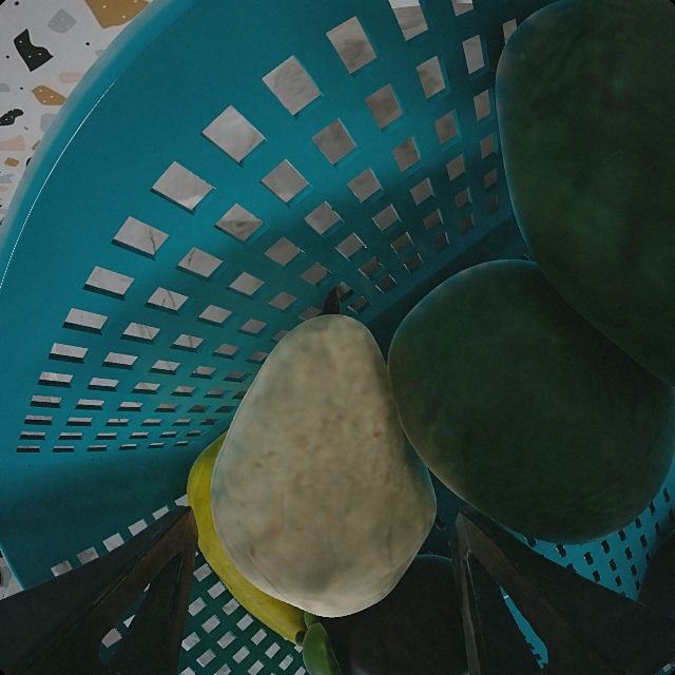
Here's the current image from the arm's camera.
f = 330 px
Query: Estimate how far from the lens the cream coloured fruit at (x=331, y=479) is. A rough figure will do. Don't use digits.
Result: Six centimetres.
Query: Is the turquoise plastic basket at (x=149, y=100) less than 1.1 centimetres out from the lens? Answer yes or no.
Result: No.
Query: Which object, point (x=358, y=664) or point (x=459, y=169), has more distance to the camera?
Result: Point (x=459, y=169).
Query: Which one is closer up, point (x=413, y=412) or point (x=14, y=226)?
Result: Point (x=14, y=226).
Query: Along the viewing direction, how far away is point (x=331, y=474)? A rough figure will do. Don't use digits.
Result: Six centimetres.
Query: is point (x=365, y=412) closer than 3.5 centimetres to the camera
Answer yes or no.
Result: No.
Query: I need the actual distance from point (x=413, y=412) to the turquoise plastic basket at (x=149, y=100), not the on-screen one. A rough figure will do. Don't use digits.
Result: Seven centimetres.
